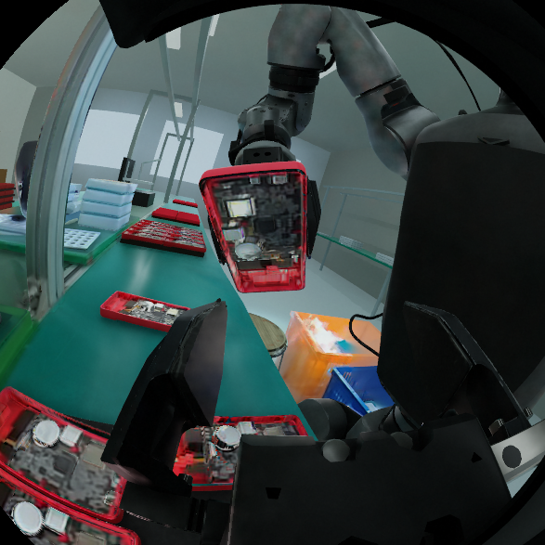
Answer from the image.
The distance between the lens and pixel column 358, row 43 is 16.7 cm.
Pixel column 421, row 231 has a depth from the camera of 16.7 cm.
The camera's distance to pixel column 374, row 105 comes out to 20.7 cm.
